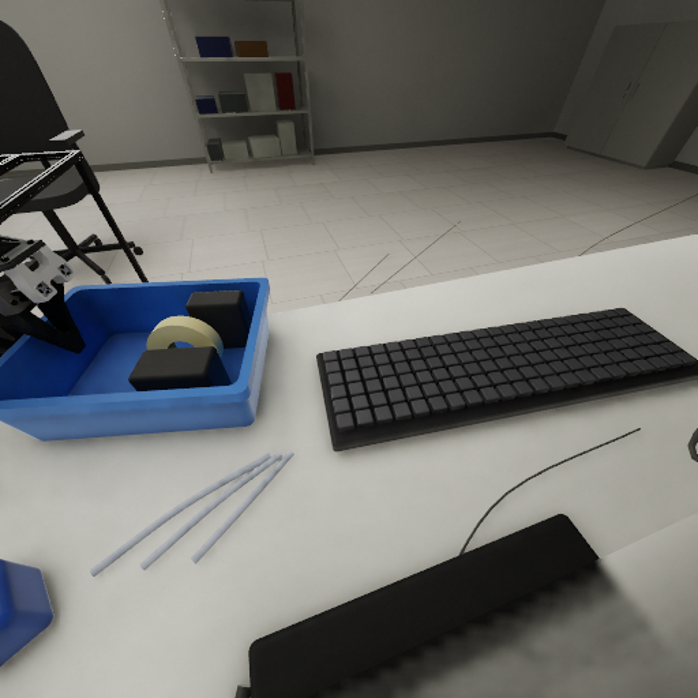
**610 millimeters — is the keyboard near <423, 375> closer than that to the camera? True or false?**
True

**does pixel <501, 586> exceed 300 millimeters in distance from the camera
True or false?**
False

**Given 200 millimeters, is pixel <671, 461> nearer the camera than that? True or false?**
False

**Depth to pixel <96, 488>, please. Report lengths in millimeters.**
259 millimeters

